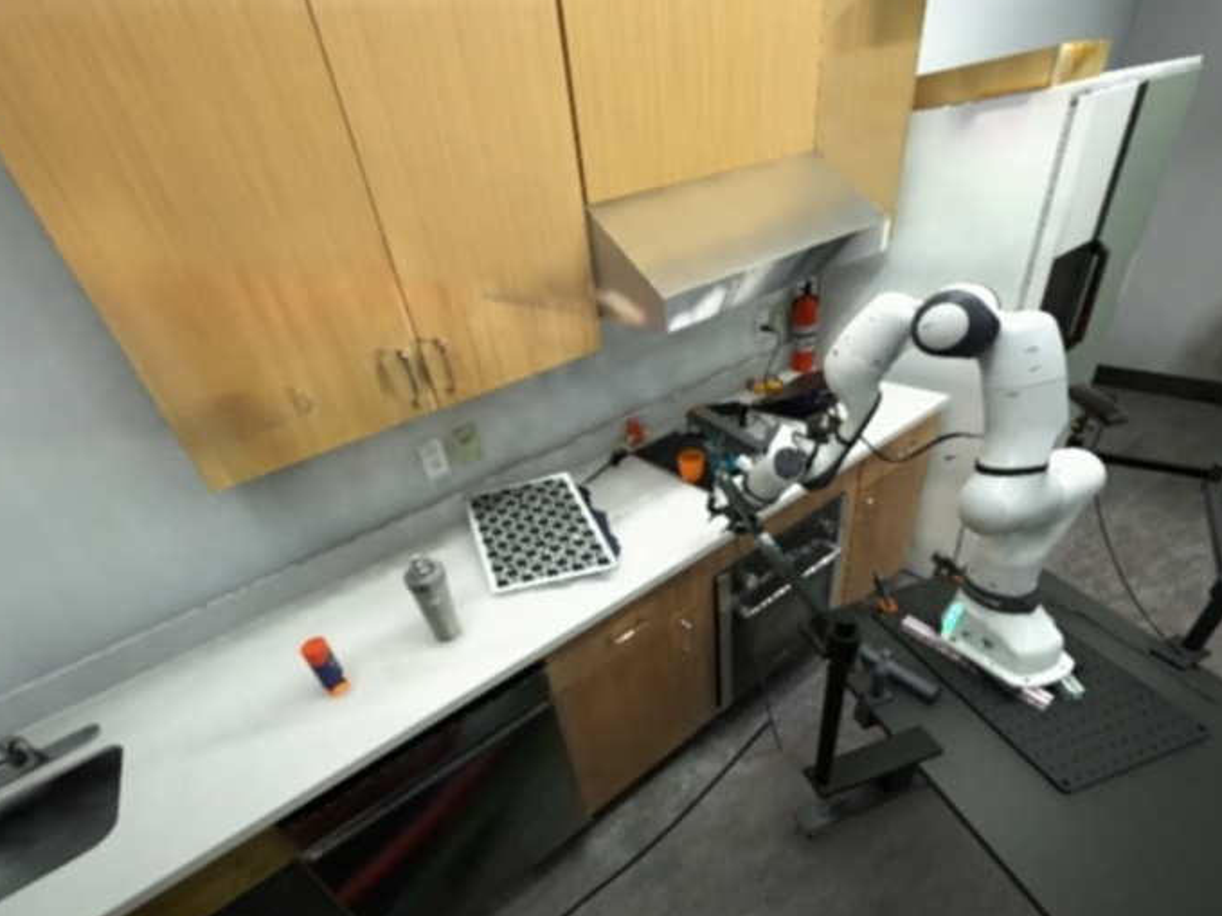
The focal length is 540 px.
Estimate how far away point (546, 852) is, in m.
1.57
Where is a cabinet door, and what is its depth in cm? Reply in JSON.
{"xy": [222, 116], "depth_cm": 80.1}
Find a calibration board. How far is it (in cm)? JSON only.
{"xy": [531, 544], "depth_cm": 146.6}
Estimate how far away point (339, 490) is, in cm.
146.6
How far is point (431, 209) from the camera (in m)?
1.00
